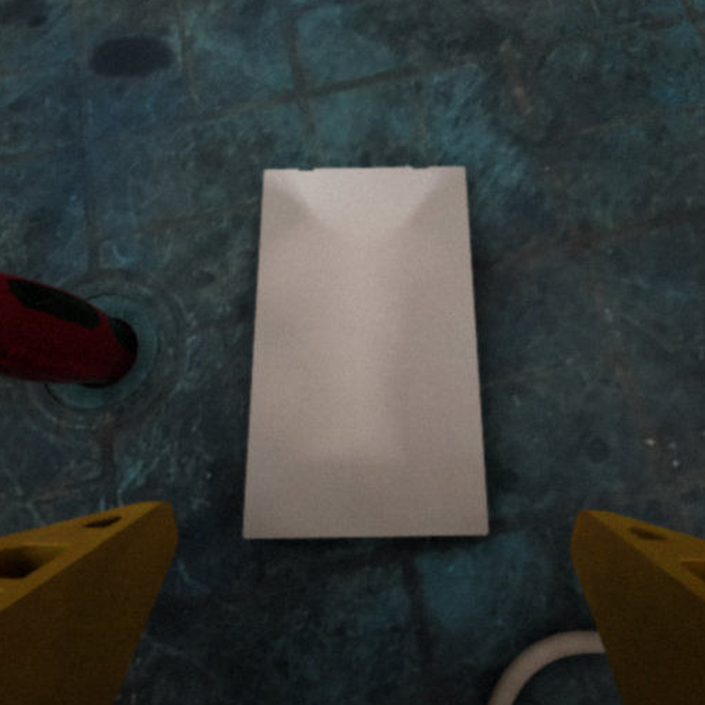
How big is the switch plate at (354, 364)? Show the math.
Real span ≈ 12.1 cm
Opposite edges: (360, 167), (365, 537)
Span in the image = √((365 − 360)² + (537 − 167)²) = 370 px
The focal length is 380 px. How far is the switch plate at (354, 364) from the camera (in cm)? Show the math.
Distance from the camera = focal length × real span / span in the image = 380 × 12.1 / 370 = 12.4 cm
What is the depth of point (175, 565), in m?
0.124
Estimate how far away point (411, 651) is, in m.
0.117
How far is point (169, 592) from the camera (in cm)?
12.2
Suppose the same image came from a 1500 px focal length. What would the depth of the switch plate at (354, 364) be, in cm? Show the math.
Distance from the camera = focal length × real span / span in the image = 1500 × 12.1 / 370 = 49.1 cm
